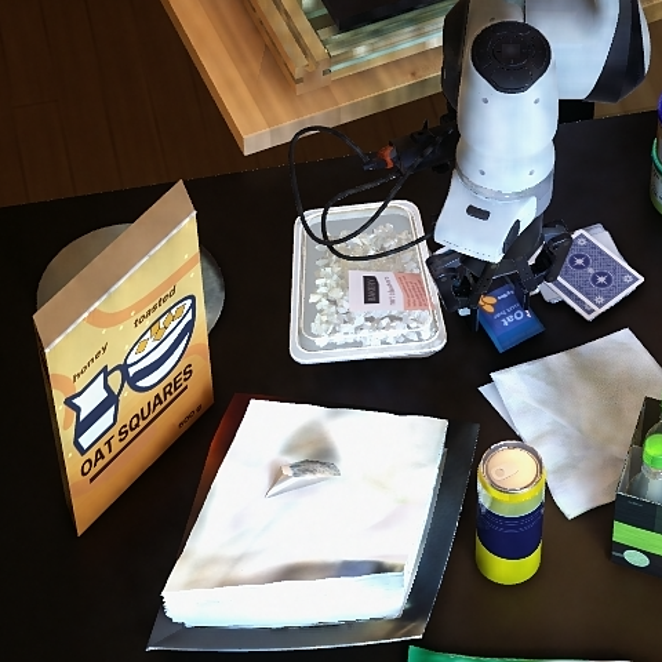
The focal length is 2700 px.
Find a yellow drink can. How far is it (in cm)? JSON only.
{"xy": [502, 487], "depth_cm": 229.2}
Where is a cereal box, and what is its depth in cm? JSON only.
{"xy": [124, 399], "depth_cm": 237.1}
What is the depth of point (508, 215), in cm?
238.0
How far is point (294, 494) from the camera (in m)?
2.37
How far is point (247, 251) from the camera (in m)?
2.64
